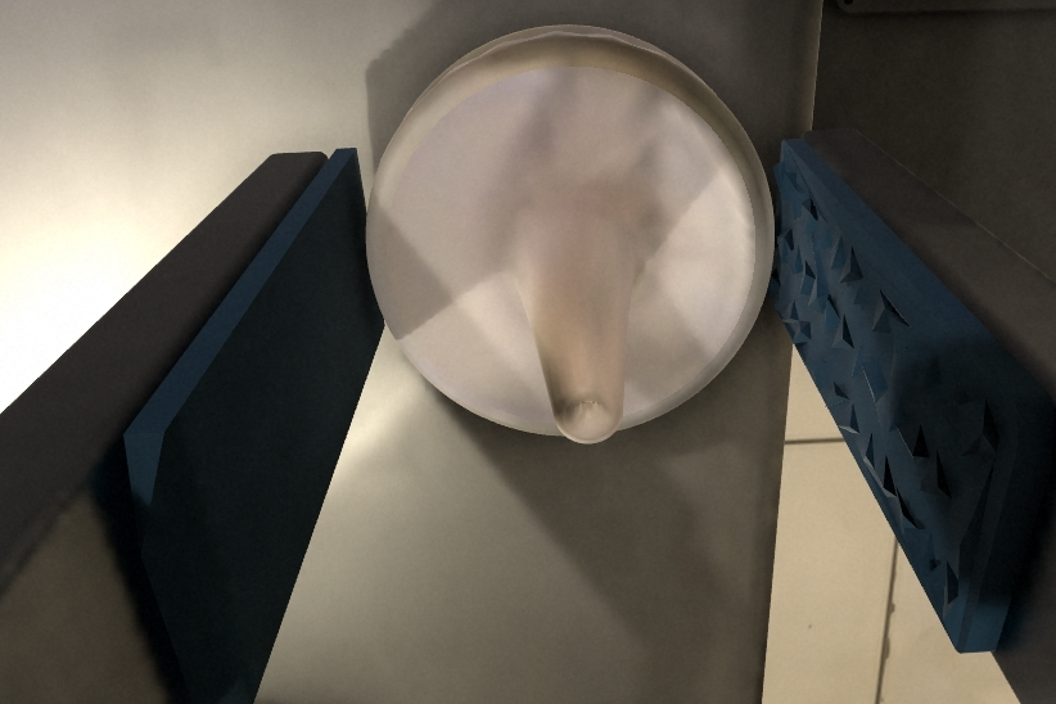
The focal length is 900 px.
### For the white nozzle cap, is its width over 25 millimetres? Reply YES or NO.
YES.

